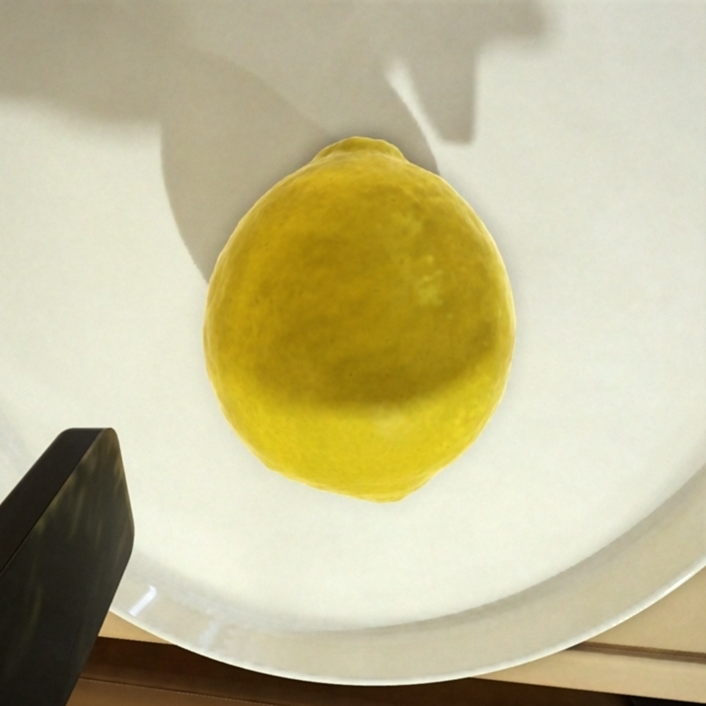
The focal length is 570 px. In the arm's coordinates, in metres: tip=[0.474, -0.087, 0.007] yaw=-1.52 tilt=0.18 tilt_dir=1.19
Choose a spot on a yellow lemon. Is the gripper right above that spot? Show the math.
Yellow lemon: pixel (346, 343)
Spot straight below the gripper: (411, 419)
Offset right in the picture ≈ -0.012 m
Offset up in the picture ≈ 0.015 m
Picture right, in the arm's axes = (cos(yaw), sin(yaw)) = (cos(-1.52), sin(-1.52)) = (0.051, -0.999)
Picture up, in the arm's axes = (-sin(yaw), cos(yaw)) = (0.999, 0.051)
Move = offset right * picture right + offset up * picture up = -0.012 * (0.051, -0.999) + 0.015 * (0.999, 0.051) = (0.014, 0.013) m
Goal = tip + move = (0.474, -0.087) + (0.014, 0.013) = (0.488, -0.074) m
Distance to move = sqrt(0.014^2 + 0.013^2) = 0.019 m
Lined up (within 0.02 m)? 0.019 < 0.02, so yes
